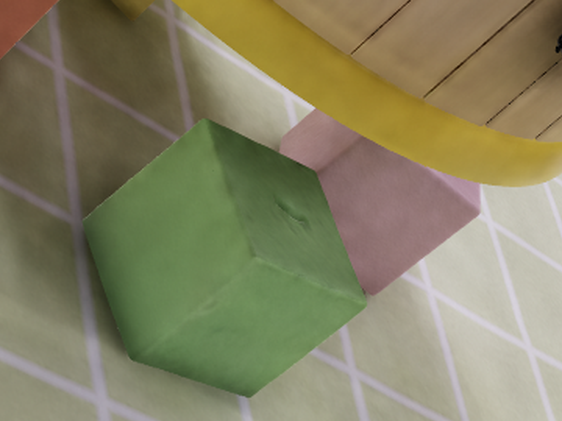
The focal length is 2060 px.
How far is the green block at column 216, row 242 from point column 430, row 97 (centimeters)? Just the number. -> 5.2
Is point column 71, row 0 farther from the camera than the green block at column 216, row 242? Write 1 for yes and 0 for no. -> 1
What is the distance between the camera and point column 183, row 139 (centimeters)? Just the number. -> 39.6
